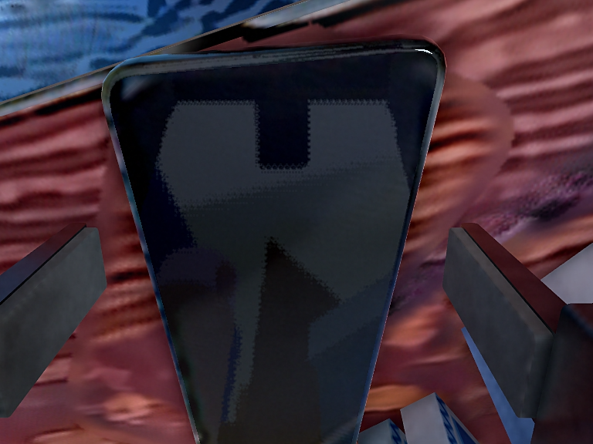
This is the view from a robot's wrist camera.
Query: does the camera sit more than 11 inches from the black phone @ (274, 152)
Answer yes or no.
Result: no
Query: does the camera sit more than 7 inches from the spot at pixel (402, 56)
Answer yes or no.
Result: no
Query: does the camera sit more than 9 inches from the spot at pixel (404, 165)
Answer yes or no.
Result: no
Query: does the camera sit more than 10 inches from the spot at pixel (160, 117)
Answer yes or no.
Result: no
